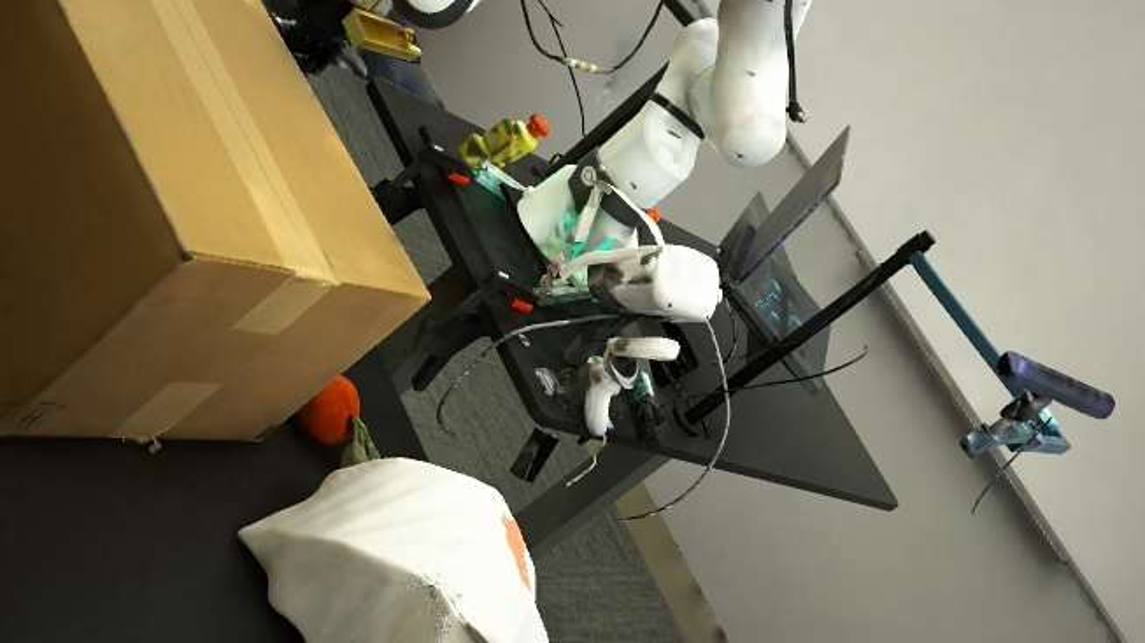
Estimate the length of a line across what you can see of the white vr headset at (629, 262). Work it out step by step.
True size: about 22.7 cm
Edges: (570, 232), (715, 306)
Apparent size = sqrt((715 - 570)^2 + (306 - 232)^2) = 163 px
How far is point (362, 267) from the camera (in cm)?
152.9
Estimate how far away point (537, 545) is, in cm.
295.7
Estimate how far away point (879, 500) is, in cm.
284.2
